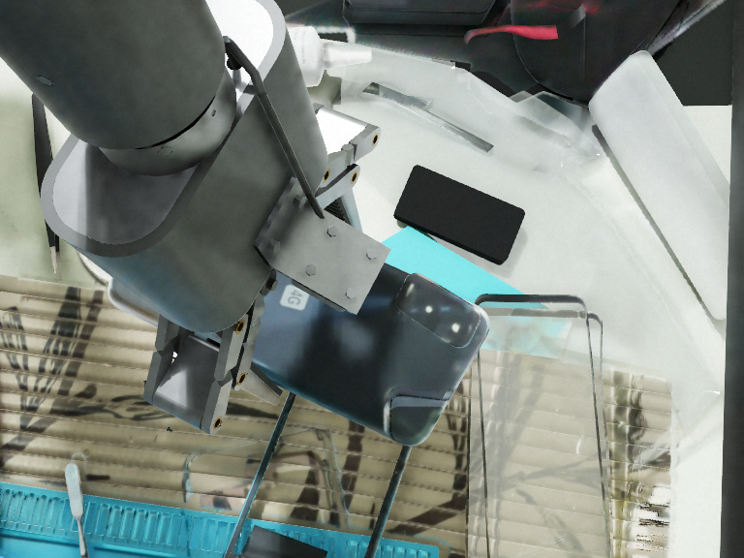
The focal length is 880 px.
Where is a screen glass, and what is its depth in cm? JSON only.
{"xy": [473, 526], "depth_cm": 47.5}
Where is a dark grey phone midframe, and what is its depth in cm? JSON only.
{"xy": [276, 546], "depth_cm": 45.2}
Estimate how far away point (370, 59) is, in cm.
52.5
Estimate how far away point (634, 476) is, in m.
0.49
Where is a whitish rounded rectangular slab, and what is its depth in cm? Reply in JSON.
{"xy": [685, 179], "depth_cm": 48.2}
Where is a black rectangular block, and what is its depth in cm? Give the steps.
Position in the image: (454, 220)
Opposite edges: (403, 190), (515, 238)
Size in the image = sqrt((515 - 403)^2 + (238 - 190)^2) = 122 px
True size: about 7.2 cm
Depth = focal length * true size / size in the image = 880 * 7.2 / 122 = 51.9 cm
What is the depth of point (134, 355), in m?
0.49
